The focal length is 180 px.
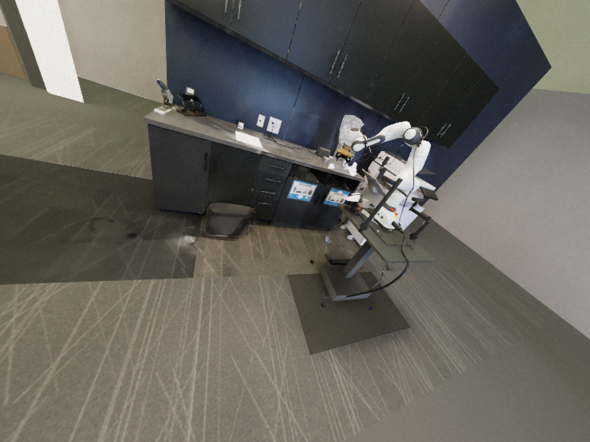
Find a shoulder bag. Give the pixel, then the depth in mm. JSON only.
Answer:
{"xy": [222, 215], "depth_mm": 1738}

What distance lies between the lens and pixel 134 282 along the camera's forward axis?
119.2 cm

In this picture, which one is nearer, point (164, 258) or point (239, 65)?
point (164, 258)

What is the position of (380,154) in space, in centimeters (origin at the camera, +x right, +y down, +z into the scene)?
(112.0, -86.9, 233.6)

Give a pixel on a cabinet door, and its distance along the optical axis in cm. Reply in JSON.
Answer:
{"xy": [231, 176], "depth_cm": 162.9}

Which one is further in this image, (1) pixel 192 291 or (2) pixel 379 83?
(2) pixel 379 83

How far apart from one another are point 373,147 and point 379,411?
2753 mm

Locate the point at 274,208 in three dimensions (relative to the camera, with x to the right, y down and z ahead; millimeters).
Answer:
(-229, -143, 2010)

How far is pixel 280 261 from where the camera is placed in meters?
1.794

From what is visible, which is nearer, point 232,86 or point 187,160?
point 187,160

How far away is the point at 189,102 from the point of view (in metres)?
1.684

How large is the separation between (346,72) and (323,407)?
98.94 inches

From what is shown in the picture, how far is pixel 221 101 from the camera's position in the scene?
5.733 feet

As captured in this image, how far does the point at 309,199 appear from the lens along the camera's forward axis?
2.059 m

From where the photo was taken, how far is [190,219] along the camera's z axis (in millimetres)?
1796

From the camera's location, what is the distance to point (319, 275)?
1.839 metres

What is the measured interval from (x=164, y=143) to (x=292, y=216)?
136.1cm

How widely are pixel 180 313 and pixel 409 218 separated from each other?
2.654 m

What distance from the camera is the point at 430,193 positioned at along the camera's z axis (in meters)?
2.152
